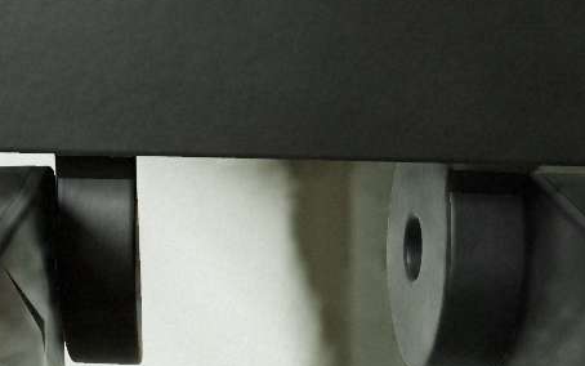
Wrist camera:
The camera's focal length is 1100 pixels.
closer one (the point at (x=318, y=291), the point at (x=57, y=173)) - The point at (x=57, y=173)
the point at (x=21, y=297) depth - 72 millimeters
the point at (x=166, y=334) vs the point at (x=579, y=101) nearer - The point at (x=579, y=101)
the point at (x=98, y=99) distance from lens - 73 millimeters
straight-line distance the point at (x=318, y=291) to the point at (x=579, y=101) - 82 millimeters
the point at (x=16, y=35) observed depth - 71 millimeters
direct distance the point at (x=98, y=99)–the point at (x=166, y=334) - 85 millimeters
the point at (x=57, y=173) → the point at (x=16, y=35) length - 17 millimeters
